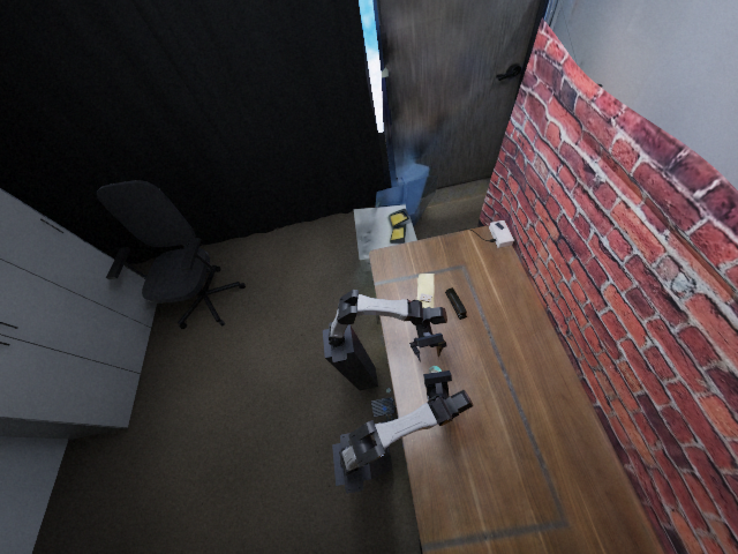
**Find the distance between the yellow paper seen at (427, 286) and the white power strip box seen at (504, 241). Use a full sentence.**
The Euclidean distance from the yellow paper seen at (427, 286) to the white power strip box seen at (504, 241) measures 45 centimetres.

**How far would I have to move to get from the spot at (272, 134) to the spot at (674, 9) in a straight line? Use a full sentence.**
In the real scene, the spot at (272, 134) and the spot at (674, 9) are separated by 218 centimetres, point to point.

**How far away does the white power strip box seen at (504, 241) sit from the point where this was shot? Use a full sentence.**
The white power strip box seen at (504, 241) lies at roughly 152 centimetres from the camera.

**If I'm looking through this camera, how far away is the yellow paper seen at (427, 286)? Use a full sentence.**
The distance from the camera to the yellow paper seen at (427, 286) comes out to 151 centimetres.

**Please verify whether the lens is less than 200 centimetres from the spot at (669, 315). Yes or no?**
yes

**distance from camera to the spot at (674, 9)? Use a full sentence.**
In this image, the depth of the spot at (674, 9) is roughly 124 centimetres.

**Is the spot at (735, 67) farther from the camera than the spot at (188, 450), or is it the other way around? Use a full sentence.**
Of the spot at (735, 67) and the spot at (188, 450), the one with the larger depth is the spot at (188, 450).

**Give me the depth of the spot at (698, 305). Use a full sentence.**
Seen from the camera, the spot at (698, 305) lies at a depth of 68 centimetres.

